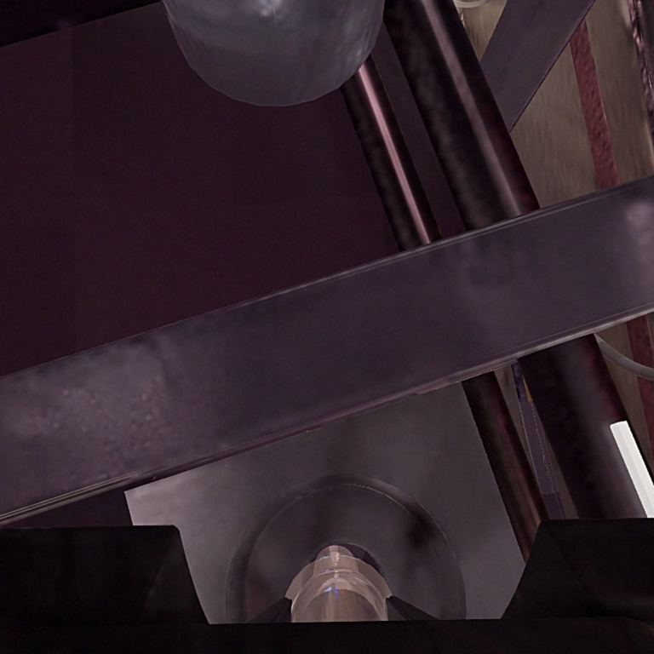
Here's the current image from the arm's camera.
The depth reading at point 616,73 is sixty centimetres.
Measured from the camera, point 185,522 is fifteen centimetres away.
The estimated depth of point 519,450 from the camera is thirty-seven centimetres.
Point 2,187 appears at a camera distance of forty-six centimetres.
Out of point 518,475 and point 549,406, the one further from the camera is point 518,475.
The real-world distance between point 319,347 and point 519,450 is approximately twenty-six centimetres.
